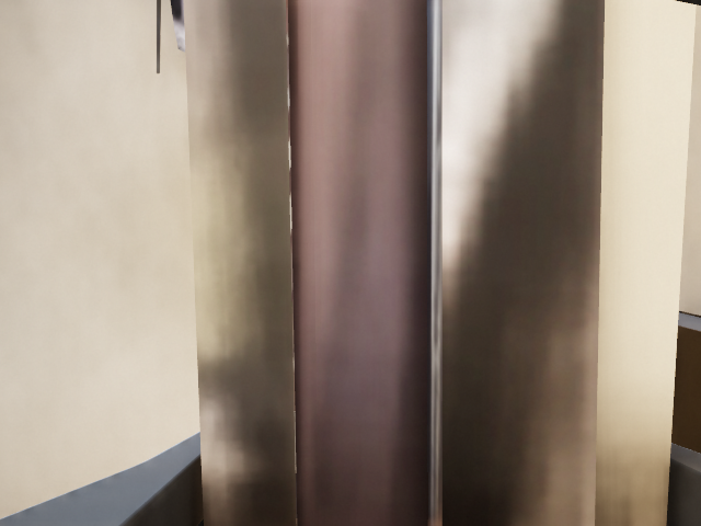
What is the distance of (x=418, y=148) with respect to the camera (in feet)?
0.29

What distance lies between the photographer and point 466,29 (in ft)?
0.25

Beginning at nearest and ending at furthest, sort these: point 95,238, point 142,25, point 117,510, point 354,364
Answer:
point 117,510, point 354,364, point 95,238, point 142,25

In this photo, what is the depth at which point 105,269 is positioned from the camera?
0.57 meters

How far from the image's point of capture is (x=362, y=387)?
0.09 meters

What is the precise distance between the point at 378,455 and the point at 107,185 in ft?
1.83

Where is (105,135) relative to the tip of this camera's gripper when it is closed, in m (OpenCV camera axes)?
(-0.236, -0.152, 0.479)

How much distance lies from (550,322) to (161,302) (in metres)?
0.54

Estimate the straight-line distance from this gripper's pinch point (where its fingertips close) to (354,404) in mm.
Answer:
39

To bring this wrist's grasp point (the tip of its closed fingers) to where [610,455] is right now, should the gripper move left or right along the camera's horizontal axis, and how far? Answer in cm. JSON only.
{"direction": "right", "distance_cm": 2.4}

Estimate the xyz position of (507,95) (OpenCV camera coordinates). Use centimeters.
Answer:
(1.8, -1.9, 7.7)

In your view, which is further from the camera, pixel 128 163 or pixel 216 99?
pixel 128 163

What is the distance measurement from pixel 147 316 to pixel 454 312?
0.53 m

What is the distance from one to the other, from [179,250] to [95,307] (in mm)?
86

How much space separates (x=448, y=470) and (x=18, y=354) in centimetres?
54.5

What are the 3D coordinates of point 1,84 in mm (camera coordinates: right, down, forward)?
(-314, -160, 591)

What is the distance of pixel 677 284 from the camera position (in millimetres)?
86

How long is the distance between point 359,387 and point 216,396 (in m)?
0.02

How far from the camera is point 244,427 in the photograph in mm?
88

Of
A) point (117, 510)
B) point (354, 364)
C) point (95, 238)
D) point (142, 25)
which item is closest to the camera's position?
point (117, 510)

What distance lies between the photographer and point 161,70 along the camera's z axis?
0.63 metres

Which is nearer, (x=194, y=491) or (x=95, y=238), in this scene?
(x=194, y=491)

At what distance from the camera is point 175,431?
1.830 ft

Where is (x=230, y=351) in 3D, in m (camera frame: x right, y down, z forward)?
(-0.016, 0.012, 0.087)

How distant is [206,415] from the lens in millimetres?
88

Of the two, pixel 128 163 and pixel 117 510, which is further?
pixel 128 163

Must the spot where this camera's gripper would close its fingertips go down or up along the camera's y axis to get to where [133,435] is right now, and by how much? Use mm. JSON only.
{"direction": "down", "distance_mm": 109}
